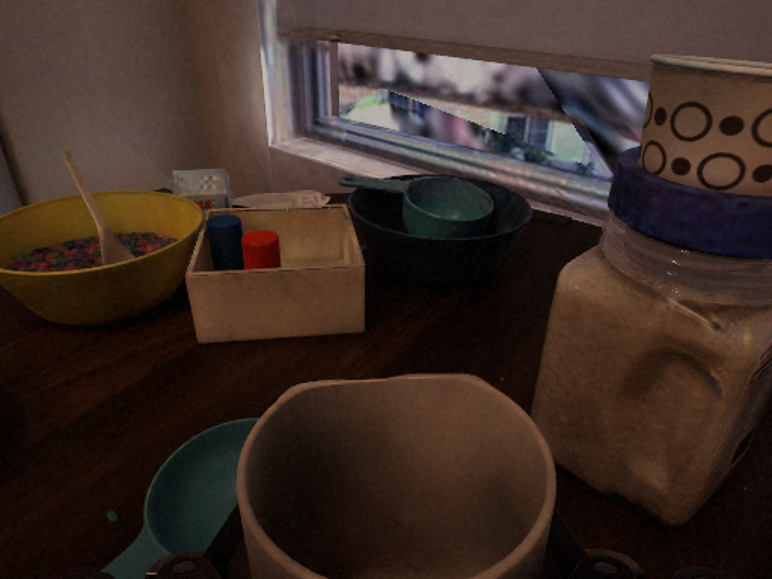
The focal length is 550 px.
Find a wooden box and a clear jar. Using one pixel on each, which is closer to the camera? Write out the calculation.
Wooden box: pixel (234, 308), depth ≈ 41.8 cm
Clear jar: pixel (697, 383), depth ≈ 25.8 cm
Compare the depths: 25.8 < 41.8
Closer to the camera: clear jar
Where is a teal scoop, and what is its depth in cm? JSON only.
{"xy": [442, 214], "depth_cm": 60.3}
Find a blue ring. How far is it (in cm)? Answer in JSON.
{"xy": [706, 229], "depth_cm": 23.5}
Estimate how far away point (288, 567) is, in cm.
11.0
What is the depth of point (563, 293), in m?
0.286
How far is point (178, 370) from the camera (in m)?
0.401
